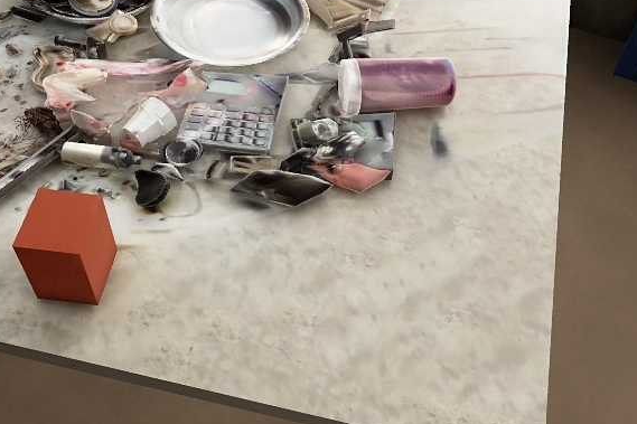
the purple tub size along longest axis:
7 inches
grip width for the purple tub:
3 inches
